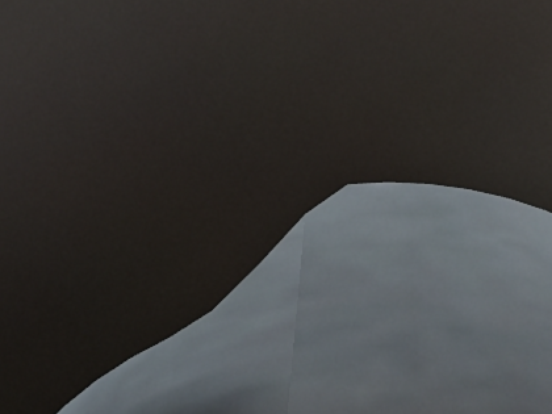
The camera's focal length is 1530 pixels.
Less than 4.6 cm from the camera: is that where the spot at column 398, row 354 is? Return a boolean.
False

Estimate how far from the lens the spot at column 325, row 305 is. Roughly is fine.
10 cm

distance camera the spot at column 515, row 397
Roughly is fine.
9 cm

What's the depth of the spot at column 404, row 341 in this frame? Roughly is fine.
10 cm

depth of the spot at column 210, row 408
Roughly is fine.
10 cm

